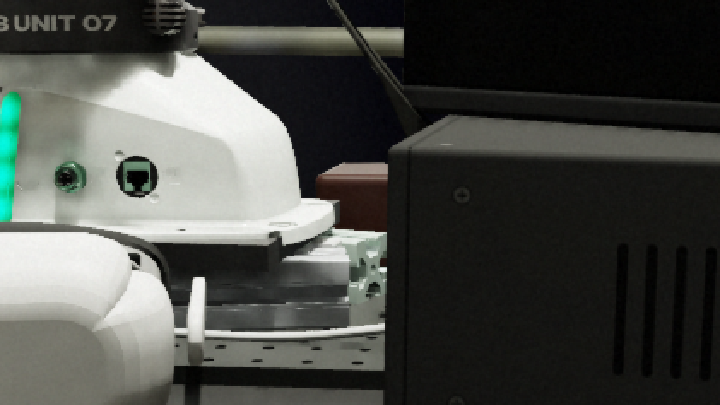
Relative to the camera, the spot at (519, 77) is deeper than the spot at (414, 344) by 0.122 m.
The camera sees the spot at (62, 5) at a depth of 0.706 m.
As the crow flies, the spot at (86, 154) to the spot at (414, 344) is 0.283 m.
The distance between the lens and the spot at (695, 253) is 0.474 m.
The depth of the spot at (474, 327) is 0.495 m.
The camera depth at the spot at (86, 154) is 0.708 m.
From the lens, the spot at (493, 127) is about 0.585 m away.
The direct distance between the spot at (474, 327) and the spot at (493, 127) works out to 0.124 m.
